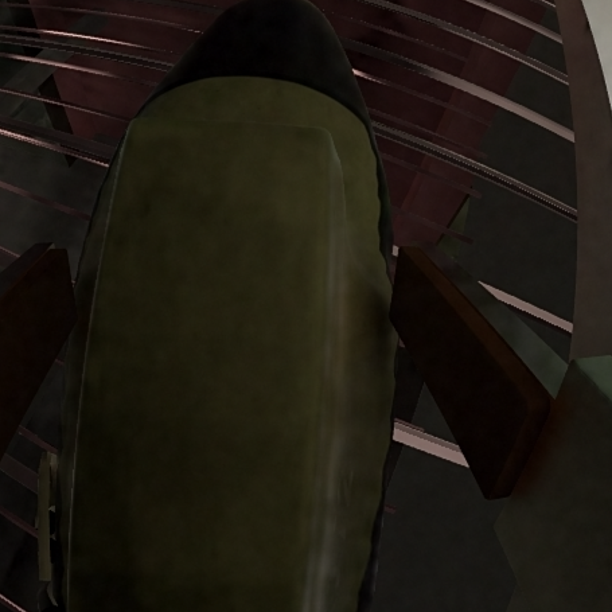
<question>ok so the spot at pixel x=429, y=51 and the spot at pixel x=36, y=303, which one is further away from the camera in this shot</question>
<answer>The spot at pixel x=429, y=51</answer>
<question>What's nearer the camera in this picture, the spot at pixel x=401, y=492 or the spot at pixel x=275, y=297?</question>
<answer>The spot at pixel x=275, y=297</answer>
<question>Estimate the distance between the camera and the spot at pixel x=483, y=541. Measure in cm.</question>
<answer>18.3 centimeters</answer>
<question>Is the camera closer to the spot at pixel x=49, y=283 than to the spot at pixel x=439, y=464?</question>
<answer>Yes</answer>
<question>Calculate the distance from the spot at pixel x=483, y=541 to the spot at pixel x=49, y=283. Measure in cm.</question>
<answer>20.0 centimeters</answer>
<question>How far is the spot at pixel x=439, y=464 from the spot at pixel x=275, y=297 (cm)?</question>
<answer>28.1 centimeters</answer>
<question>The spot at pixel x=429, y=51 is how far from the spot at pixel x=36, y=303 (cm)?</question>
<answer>70.9 centimeters</answer>
